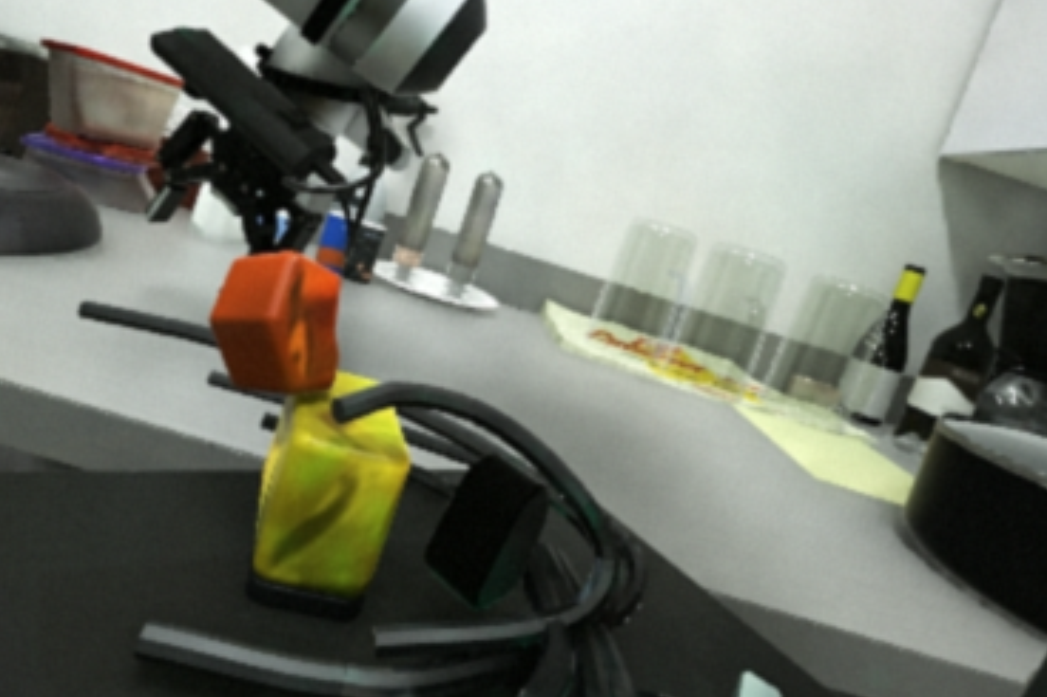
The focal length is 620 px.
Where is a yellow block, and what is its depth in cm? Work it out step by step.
Location: (305, 519)
Edge pixels: (290, 250), (340, 622)
Size in pixels = sqrt((340 - 290)^2 + (622 - 250)^2) = 375 px
Actual size ≈ 10.9 cm
Depth = focal length * actual size / size in pixels = 620 * 10.9 / 375 = 18.0 cm
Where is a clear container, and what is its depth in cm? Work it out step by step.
Location: (849, 359)
Edge pixels: (802, 426), (861, 285)
Size in pixels = sqrt((861 - 802)^2 + (426 - 285)^2) = 153 px
Actual size ≈ 21.6 cm
Depth = focal length * actual size / size in pixels = 620 * 21.6 / 153 = 87.5 cm
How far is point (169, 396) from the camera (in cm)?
39.2
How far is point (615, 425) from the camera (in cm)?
62.5
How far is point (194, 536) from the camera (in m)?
0.195
